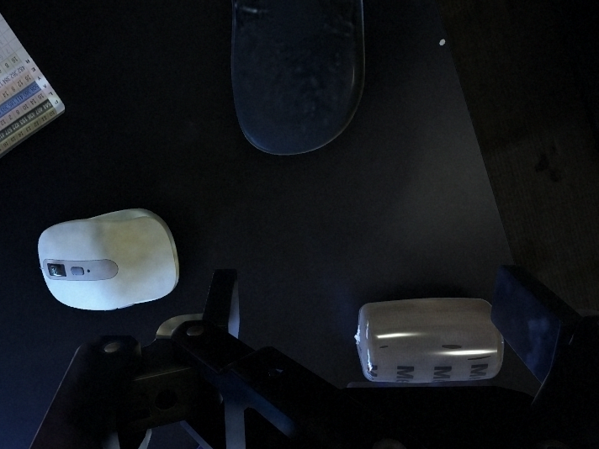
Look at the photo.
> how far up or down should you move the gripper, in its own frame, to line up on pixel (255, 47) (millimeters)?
It's 79 millimeters up.
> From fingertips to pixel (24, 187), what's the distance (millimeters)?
Around 254 millimeters to pixel (24, 187).
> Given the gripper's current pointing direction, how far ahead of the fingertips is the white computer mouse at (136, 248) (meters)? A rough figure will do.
0.12 meters more.
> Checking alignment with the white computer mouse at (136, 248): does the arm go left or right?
Left, as far as I can tell.
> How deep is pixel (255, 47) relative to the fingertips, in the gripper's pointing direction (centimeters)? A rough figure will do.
Roughly 11 centimeters ahead of the tips.
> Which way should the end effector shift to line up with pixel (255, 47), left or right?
I'm going with left.
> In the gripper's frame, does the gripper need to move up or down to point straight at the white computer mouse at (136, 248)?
It's down.
